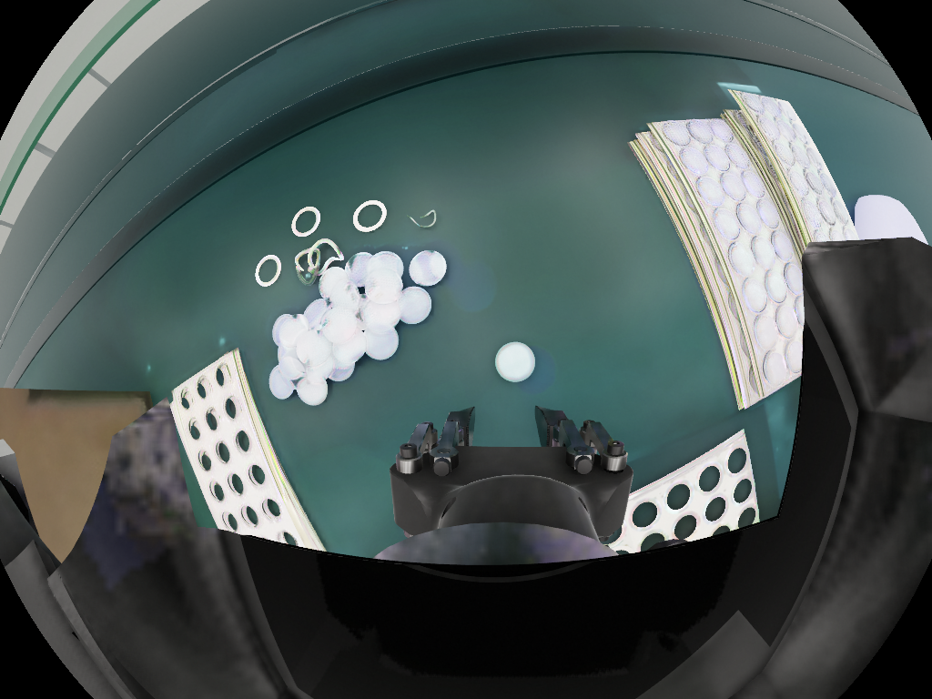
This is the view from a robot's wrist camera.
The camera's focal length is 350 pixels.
**What is the vertical displacement of the perforated sheet located at x=310, y=534 from the gripper axis in the gripper's frame? In inches, please. Roughly is fine.**
5 in down

**Tool frame: the small round disc located at x=515, y=359's up/down offset from the tool axis? In inches, please. Roughly is fine.**
1 in up

**What's the vertical misalignment between the gripper heading and the surface at x=319, y=311, seen in the wrist cam? In inches, please. Roughly is fine.**
3 in up

**Would the jaws have to travel up or down in the wrist-cam image to be aimed directly at the surface at x=251, y=486?**
down

**Find the depth of the small round disc located at x=515, y=359. In inches, please. Roughly is fine.**
approximately 11 in

**How far is the surface at x=319, y=311 beyond where the jaws currently end, along the gripper axis? In inches, please. Roughly is fine.**
approximately 2 in

